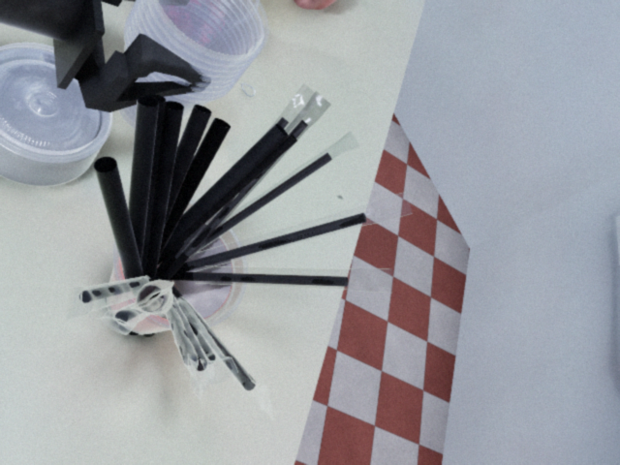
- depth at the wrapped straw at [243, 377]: 1 ft
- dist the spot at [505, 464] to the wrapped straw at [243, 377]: 4 ft
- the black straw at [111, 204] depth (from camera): 1 ft
